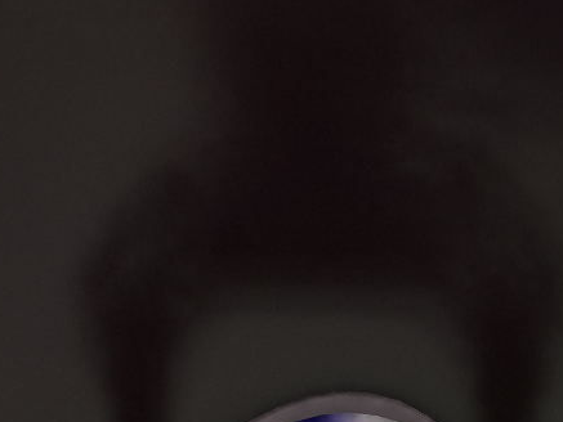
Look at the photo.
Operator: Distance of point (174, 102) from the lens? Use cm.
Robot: 20.7 centimetres
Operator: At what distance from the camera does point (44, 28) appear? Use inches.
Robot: 8.0 inches
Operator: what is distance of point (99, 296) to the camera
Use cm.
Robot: 21.9 centimetres
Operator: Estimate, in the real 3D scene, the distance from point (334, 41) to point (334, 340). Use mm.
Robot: 56 millimetres
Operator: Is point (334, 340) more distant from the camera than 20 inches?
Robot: no
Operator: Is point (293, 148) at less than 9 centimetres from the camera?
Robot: no
